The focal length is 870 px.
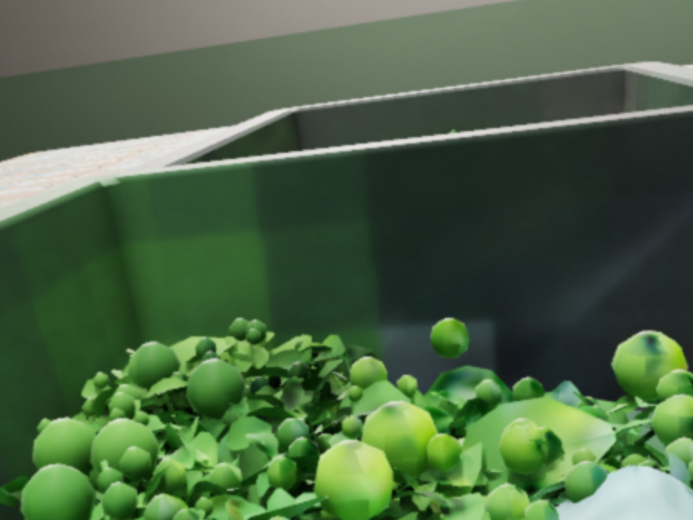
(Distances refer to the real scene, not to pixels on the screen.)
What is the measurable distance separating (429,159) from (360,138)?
32.8cm

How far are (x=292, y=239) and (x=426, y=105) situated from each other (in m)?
0.326

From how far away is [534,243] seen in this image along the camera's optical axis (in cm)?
28.0

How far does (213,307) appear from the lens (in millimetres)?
297

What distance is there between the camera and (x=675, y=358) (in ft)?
0.650

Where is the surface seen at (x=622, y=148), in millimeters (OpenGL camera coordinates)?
(81, 32, -273)

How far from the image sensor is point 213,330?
29.8 centimetres

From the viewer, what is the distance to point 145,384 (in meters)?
0.242

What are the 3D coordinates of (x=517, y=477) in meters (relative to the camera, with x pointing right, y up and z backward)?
(0.033, -0.043, -0.169)

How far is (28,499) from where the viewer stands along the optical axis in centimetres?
16.8

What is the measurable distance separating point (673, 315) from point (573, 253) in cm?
3.6

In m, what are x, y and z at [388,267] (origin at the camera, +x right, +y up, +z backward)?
(0.013, -0.003, -0.287)

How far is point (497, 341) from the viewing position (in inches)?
11.26

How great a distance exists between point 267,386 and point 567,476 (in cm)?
10.7

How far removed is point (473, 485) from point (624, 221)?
0.440 ft

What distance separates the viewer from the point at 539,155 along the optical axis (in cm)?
27.7

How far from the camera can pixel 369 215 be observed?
0.938 ft

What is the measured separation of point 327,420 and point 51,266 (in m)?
0.097
